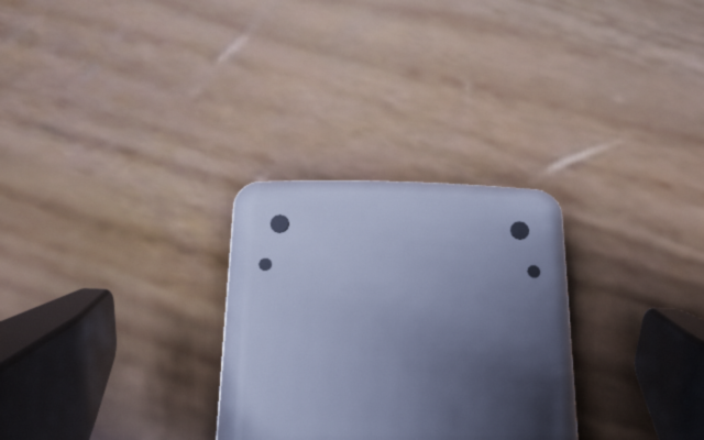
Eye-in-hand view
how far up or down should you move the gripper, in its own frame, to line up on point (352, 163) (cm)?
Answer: It's 1.5 cm up.
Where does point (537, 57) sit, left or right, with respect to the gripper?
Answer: Looks like right.
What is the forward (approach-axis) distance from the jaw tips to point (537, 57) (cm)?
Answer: 5.0 cm more.
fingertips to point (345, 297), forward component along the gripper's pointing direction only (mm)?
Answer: 13 mm from the fingertips.
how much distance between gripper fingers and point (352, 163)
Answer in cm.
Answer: roughly 3.9 cm
